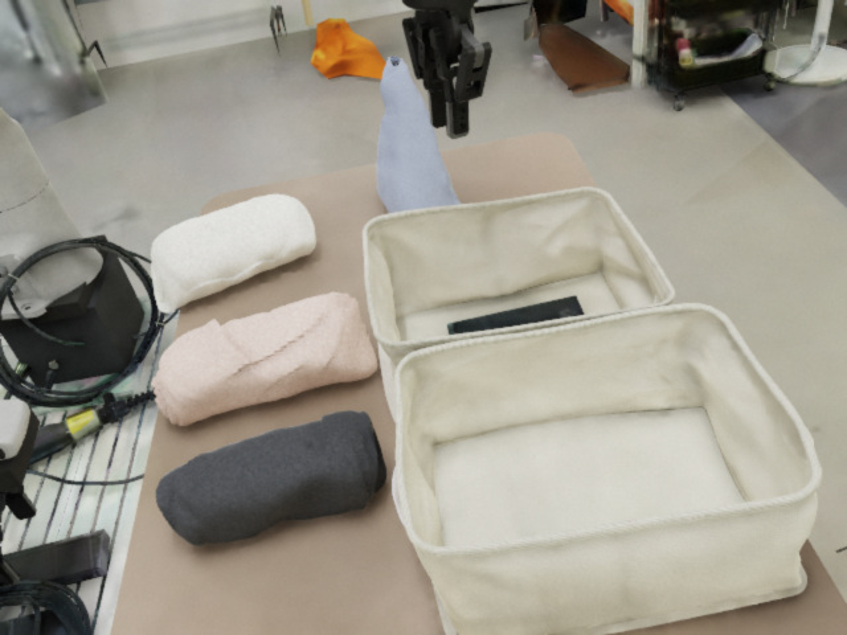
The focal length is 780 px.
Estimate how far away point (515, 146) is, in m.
1.246
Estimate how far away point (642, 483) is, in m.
0.703
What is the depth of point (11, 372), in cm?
102.0
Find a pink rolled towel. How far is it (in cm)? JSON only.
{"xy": [326, 351], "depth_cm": 82.5}
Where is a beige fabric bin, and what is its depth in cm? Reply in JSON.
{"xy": [584, 437], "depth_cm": 75.6}
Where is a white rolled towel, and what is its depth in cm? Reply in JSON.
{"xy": [211, 240], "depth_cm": 100.3}
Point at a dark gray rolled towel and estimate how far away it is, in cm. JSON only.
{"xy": [215, 491], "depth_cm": 69.6}
